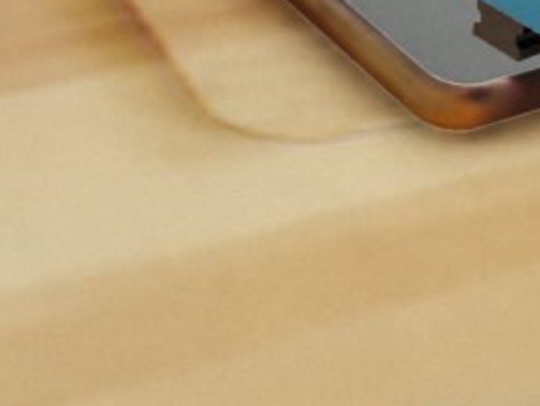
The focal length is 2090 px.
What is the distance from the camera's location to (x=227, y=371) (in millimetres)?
349

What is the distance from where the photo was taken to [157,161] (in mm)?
393

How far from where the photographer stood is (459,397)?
1.154ft

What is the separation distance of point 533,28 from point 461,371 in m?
0.147

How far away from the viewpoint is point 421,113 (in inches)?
16.16

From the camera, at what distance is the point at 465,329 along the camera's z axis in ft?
1.202

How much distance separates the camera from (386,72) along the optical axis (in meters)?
0.416

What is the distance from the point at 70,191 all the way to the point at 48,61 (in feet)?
0.137

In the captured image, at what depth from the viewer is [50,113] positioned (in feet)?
1.314

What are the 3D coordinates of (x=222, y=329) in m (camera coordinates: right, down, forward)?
(-0.008, 0.022, 0.357)

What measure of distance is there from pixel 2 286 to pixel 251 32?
9.9 centimetres

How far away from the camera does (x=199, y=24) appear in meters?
0.432

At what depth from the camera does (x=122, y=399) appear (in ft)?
1.116

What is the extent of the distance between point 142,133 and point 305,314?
0.057m

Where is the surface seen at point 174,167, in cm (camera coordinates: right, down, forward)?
(-1.8, -0.7, 39.2)

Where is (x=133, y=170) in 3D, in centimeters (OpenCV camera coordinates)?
(-2.5, -0.6, 39.0)

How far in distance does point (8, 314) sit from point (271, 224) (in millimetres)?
56
